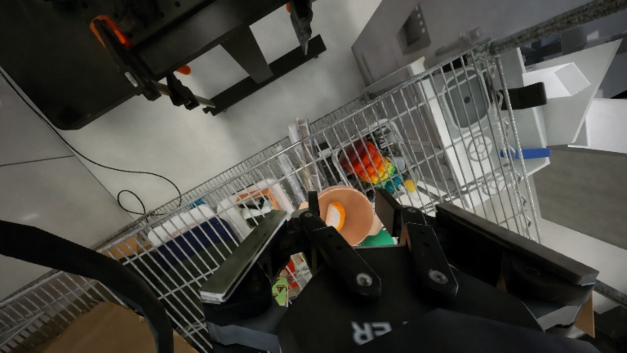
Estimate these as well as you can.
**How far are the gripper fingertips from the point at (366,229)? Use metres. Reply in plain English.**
Straight-line range from the fingertips to the point at (366,229): 0.230 m.

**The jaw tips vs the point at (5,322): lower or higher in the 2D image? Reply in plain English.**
The jaw tips are higher in the 2D image.

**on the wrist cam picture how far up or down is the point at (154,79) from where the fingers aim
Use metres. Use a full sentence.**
The vertical component of the point at (154,79)'s offset from the gripper axis, in the wrist image, is 0.117 m up.

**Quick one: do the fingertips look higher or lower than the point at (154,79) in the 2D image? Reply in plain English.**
The fingertips are lower in the 2D image.

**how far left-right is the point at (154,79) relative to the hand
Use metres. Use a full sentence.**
Laterally, the point at (154,79) lies away from the gripper tips by 0.259 m left.

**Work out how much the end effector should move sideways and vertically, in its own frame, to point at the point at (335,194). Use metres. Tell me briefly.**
You'd move 0.024 m right and 0.085 m down.

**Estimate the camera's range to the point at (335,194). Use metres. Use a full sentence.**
The image puts the point at (335,194) at a depth of 0.397 m.

